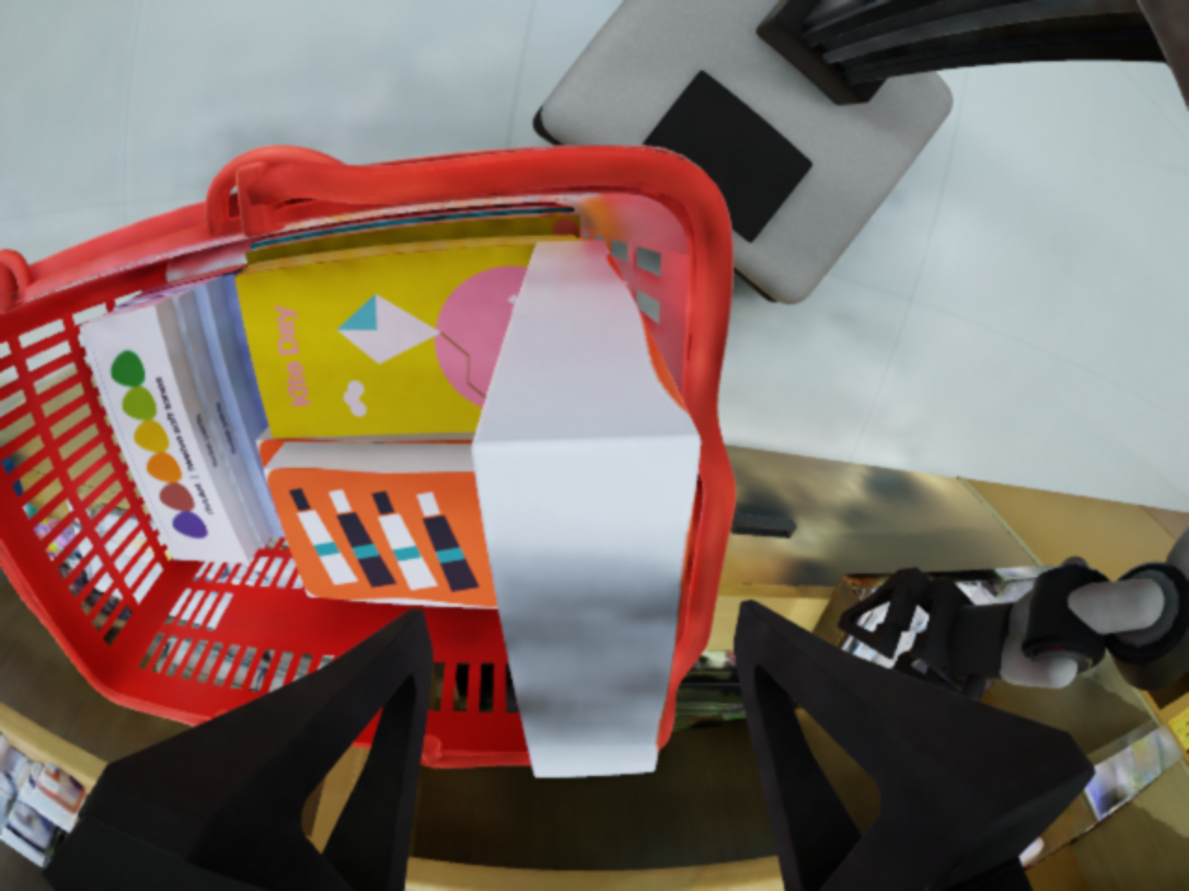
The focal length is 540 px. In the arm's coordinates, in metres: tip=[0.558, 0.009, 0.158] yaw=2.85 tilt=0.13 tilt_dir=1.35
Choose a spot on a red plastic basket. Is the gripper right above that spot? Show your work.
Red plastic basket: pixel (275, 615)
Where the gripper would land: (569, 332)
Offset right in the image ≈ -0.239 m
Offset up in the image ≈ -0.200 m
Image right, in the arm's axes = (cos(yaw), sin(yaw)) = (cos(2.85), sin(2.85)) = (-0.958, 0.287)
Image up, in the arm's axes = (-sin(yaw), cos(yaw)) = (-0.287, -0.958)
Move = offset right × image right + offset up × image up = -0.239 × (-0.958, 0.287) + (-0.200) × (-0.287, -0.958) = (0.286, 0.123) m
Target = tip + move = (0.558, 0.009) + (0.286, 0.123) = (0.844, 0.132) m
Length of the move = √(0.286² + 0.123²) = 0.311 m
Lined up (within 0.02 m)? 0.311 ≥ 0.02, so no
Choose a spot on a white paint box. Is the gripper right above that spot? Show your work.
White paint box: pixel (233, 468)
Where the gripper would land: (569, 332)
Offset right in the image ≈ -0.258 m
Offset up in the image ≈ -0.093 m
Image right, in the arm's axes = (cos(yaw), sin(yaw)) = (cos(2.85), sin(2.85)) = (-0.958, 0.287)
Image up, in the arm's axes = (-sin(yaw), cos(yaw)) = (-0.287, -0.958)
Move = offset right × image right + offset up × image up = -0.258 × (-0.958, 0.287) + (-0.093) × (-0.287, -0.958) = (0.274, 0.015) m
Target = tip + move = (0.558, 0.009) + (0.274, 0.015) = (0.832, 0.024) m
Length of the move = √(0.274² + 0.015²) = 0.274 m
Lined up (within 0.02 m)? 0.274 ≥ 0.02, so no
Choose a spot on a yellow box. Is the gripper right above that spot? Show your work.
Yellow box: pixel (378, 234)
Where the gripper would land: (569, 332)
Offset right in the image ≈ -0.116 m
Offset up in the image ≈ 0.057 m
Image right, in the arm's axes = (cos(yaw), sin(yaw)) = (cos(2.85), sin(2.85)) = (-0.958, 0.287)
Image up, in the arm's axes = (-sin(yaw), cos(yaw)) = (-0.287, -0.958)
Move = offset right × image right + offset up × image up = -0.116 × (-0.958, 0.287) + 0.057 × (-0.287, -0.958) = (0.095, -0.088) m
Target = tip + move = (0.558, 0.009) + (0.095, -0.088) = (0.653, -0.079) m
Length of the move = √(0.095² + (-0.088)²) = 0.129 m
Lined up (within 0.02 m)? 0.129 ≥ 0.02, so no
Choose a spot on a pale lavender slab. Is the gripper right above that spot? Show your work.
Pale lavender slab: pixel (222, 361)
Where the gripper would land: (569, 332)
Offset right in the image ≈ -0.251 m
Offset up in the image ≈ -0.014 m
Image right, in the arm's axes = (cos(yaw), sin(yaw)) = (cos(2.85), sin(2.85)) = (-0.958, 0.287)
Image up, in the arm's axes = (-sin(yaw), cos(yaw)) = (-0.287, -0.958)
Move = offset right × image right + offset up × image up = -0.251 × (-0.958, 0.287) + (-0.014) × (-0.287, -0.958) = (0.244, -0.059) m
Target = tip + move = (0.558, 0.009) + (0.244, -0.059) = (0.802, -0.050) m
Length of the move = √(0.244² + (-0.059)²) = 0.251 m
Lined up (within 0.02 m)? 0.251 ≥ 0.02, so no
